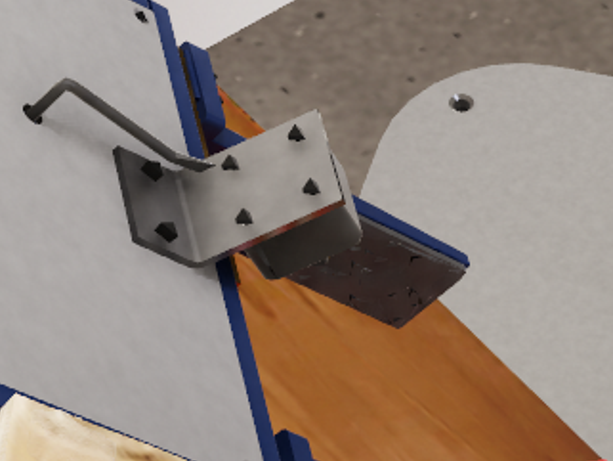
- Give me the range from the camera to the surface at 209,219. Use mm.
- About 692 mm
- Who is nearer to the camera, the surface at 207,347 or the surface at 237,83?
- The surface at 207,347
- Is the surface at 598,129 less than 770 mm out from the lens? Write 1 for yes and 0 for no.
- 0
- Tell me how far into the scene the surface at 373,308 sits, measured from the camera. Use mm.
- About 800 mm
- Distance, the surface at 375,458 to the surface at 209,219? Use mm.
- About 261 mm
